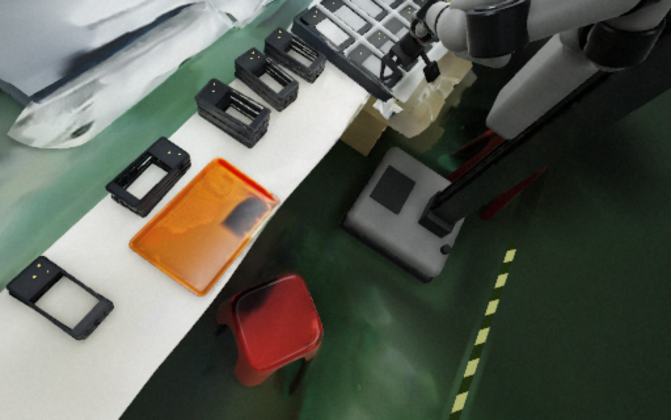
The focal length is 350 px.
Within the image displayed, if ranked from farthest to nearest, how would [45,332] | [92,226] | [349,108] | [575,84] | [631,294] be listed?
[631,294], [349,108], [575,84], [92,226], [45,332]

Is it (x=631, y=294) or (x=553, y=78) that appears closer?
(x=553, y=78)

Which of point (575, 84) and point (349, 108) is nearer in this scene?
point (575, 84)

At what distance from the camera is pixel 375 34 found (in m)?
1.077

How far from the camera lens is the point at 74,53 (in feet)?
2.349

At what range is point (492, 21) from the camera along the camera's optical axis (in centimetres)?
48.9

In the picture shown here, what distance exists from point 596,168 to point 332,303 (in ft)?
6.418

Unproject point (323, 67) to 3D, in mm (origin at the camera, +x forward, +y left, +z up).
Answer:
(998, 36, 409)

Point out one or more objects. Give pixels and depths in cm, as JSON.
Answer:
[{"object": "red plastic stool", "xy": [270, 327], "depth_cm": 100.5}, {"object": "orange tray", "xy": [206, 204], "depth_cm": 78.8}, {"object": "white compartment tray", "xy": [311, 40], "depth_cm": 102.7}]

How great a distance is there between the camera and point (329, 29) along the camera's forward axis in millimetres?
1048

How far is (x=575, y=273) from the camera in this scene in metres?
1.868

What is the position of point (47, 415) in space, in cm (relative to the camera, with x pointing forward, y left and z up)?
(58.8, 48.7, -34.8)

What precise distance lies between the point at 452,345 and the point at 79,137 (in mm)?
1552

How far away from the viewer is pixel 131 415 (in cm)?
118.7

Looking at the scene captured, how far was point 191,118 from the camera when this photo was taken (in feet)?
2.828

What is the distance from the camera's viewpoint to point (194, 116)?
867 mm

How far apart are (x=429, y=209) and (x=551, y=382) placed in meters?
1.002

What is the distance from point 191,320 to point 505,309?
1511 millimetres
